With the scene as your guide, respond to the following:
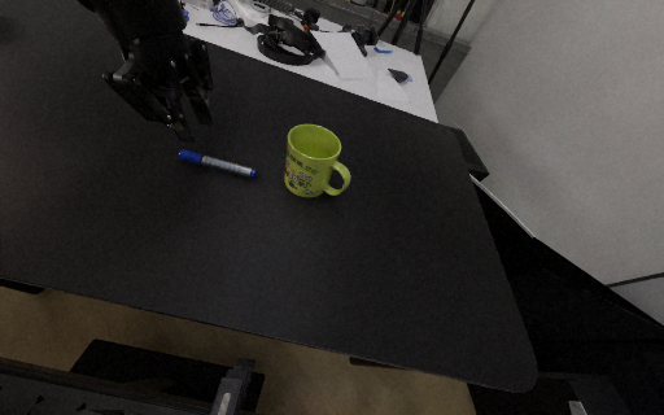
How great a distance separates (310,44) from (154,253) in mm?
794

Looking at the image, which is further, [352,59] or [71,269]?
[352,59]

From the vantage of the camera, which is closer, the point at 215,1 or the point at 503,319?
the point at 503,319

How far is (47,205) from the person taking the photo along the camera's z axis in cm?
26.5

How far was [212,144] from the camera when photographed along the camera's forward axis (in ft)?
1.29

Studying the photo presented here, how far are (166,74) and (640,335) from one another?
1.35 metres

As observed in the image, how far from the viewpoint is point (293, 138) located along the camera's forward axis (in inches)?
13.40

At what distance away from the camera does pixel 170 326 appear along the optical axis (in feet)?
2.60

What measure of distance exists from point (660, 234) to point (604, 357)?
45.5 cm

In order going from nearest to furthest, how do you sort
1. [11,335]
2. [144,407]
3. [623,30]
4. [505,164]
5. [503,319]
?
1. [144,407]
2. [503,319]
3. [11,335]
4. [623,30]
5. [505,164]

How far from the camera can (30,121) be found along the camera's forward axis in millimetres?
328

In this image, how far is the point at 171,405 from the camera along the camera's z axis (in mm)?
171

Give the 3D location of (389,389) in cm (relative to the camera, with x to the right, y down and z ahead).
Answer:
(23.8, 75.2, 84.9)

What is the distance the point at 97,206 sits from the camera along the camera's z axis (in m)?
0.28

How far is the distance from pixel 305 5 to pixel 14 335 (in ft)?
6.86

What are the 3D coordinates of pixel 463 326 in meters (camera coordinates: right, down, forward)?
(0.199, 0.179, 0.311)

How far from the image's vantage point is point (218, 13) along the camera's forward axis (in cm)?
81.3
